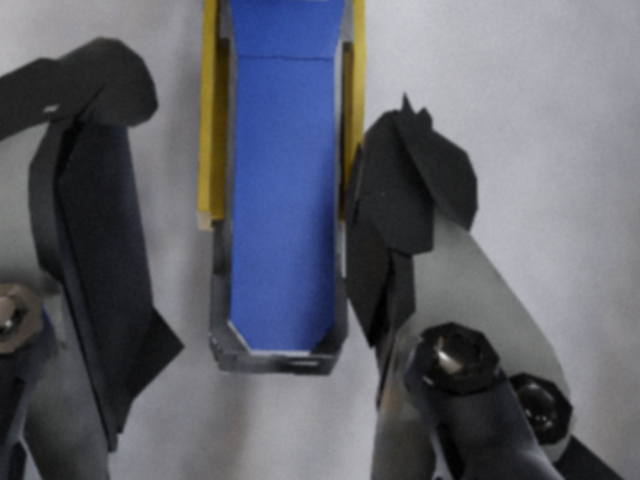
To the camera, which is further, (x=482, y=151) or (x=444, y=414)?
(x=482, y=151)

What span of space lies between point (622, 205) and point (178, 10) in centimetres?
13.7

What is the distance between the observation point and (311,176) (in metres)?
0.143

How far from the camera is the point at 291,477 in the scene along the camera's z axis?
0.675 feet

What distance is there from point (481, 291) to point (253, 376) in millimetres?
118

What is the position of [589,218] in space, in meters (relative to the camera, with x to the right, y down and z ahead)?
(0.071, -0.006, 0.221)

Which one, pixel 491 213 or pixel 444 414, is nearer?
pixel 444 414

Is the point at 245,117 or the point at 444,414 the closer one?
the point at 444,414

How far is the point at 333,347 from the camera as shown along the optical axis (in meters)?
0.151

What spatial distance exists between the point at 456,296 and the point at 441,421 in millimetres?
24

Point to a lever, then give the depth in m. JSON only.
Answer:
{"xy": [281, 65], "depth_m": 0.148}

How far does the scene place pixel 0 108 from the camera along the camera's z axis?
0.088 m

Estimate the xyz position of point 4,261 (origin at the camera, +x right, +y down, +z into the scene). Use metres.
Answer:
(-0.034, 0.002, 0.083)

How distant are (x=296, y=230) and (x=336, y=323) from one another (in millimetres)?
22

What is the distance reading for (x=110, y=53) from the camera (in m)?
0.098

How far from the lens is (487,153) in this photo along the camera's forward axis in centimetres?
22.6

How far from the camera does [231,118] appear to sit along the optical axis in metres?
0.152

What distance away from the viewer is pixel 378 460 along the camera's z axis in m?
0.103
